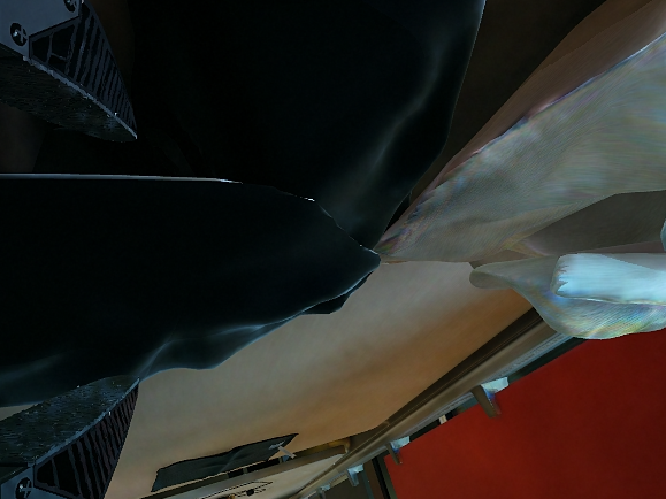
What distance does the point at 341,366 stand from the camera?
805 mm

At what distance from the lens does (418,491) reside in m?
1.513

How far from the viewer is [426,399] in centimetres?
127.5

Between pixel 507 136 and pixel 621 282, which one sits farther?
pixel 621 282

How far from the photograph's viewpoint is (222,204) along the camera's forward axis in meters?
0.183

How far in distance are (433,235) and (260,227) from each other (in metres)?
0.153

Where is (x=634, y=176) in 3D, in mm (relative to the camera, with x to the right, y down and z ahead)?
(144, -35, 251)

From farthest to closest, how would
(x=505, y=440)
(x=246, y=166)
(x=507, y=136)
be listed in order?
1. (x=505, y=440)
2. (x=507, y=136)
3. (x=246, y=166)

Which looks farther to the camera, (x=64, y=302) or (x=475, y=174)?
(x=475, y=174)

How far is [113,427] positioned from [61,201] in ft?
0.225

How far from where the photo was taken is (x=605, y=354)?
0.800 m

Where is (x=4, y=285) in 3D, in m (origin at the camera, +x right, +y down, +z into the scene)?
(-0.103, 0.011, 0.160)

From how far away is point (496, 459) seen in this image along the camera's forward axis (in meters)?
1.116

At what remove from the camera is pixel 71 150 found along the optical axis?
22.5 cm

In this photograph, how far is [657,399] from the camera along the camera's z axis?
2.392 feet

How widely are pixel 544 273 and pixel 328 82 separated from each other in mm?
182

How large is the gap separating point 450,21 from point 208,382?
0.560m
